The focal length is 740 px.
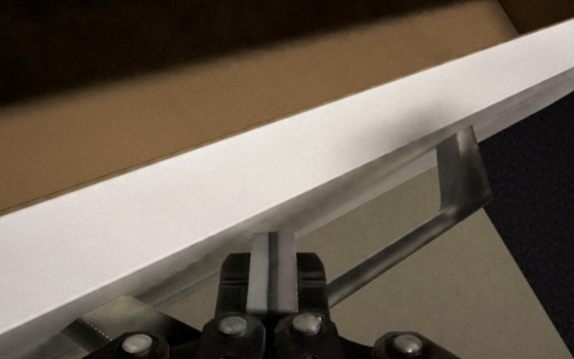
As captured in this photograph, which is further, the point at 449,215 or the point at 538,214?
the point at 538,214

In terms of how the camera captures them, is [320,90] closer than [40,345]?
No

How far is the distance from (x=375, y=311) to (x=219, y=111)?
3.584 ft

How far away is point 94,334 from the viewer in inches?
6.25

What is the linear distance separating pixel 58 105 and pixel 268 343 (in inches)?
8.72

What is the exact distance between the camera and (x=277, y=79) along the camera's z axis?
430 millimetres

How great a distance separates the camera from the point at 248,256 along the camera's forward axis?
17.7cm

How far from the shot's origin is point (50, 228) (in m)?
0.13

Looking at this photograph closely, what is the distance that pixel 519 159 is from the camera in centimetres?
198.8

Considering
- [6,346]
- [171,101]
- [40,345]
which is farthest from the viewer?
[171,101]

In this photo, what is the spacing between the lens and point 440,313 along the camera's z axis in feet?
5.03

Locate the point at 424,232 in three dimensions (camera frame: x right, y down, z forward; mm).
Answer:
(44, 17, 239)

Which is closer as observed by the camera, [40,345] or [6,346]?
[6,346]

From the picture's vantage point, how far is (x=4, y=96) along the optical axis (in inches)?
12.54

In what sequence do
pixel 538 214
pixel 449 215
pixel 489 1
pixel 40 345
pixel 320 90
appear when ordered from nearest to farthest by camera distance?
pixel 40 345
pixel 449 215
pixel 320 90
pixel 489 1
pixel 538 214

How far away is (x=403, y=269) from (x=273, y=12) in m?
1.14

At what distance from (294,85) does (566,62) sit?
18.7 centimetres

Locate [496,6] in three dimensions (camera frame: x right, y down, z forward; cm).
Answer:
(18.2, -15.0, 64.2)

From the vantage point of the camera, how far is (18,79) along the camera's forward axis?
1.071ft

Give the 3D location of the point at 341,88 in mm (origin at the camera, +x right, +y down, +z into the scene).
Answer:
(34, -57, 463)

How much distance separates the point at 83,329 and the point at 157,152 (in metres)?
0.20

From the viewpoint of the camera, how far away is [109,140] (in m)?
0.34

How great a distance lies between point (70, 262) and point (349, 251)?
1.34m
